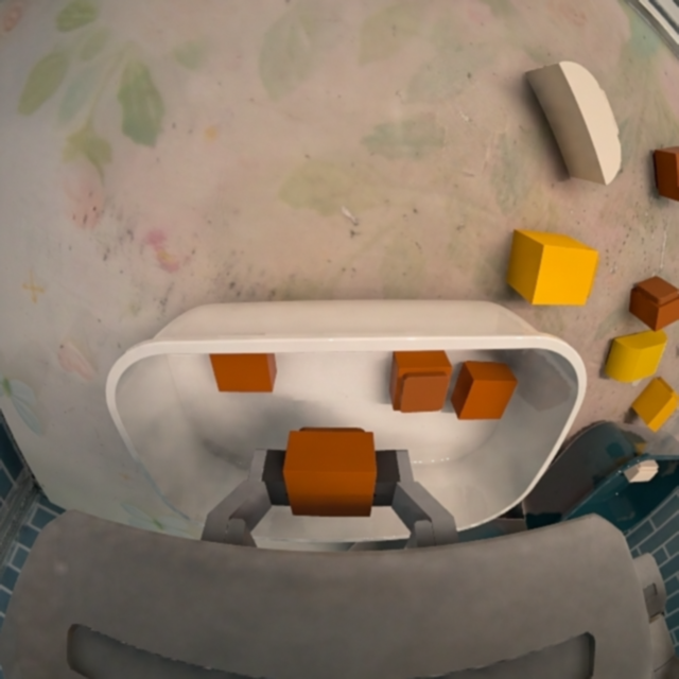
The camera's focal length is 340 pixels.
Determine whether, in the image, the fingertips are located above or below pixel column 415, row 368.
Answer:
In the image, the fingertips are below pixel column 415, row 368.
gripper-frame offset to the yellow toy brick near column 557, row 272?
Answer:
112 millimetres right, 65 millimetres up and 51 millimetres forward.
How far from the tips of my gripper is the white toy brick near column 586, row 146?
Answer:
188 millimetres.
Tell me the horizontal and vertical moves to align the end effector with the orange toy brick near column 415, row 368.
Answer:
45 millimetres right and 1 millimetre up.
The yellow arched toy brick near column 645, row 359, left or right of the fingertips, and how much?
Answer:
239 millimetres right.
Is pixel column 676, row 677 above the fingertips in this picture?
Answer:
No.
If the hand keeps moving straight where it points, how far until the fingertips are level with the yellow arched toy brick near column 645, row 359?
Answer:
61 millimetres.
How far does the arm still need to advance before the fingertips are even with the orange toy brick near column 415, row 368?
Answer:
59 millimetres.
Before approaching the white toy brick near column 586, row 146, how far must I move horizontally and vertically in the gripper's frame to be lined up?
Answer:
Shift 123 millimetres right and 130 millimetres up.
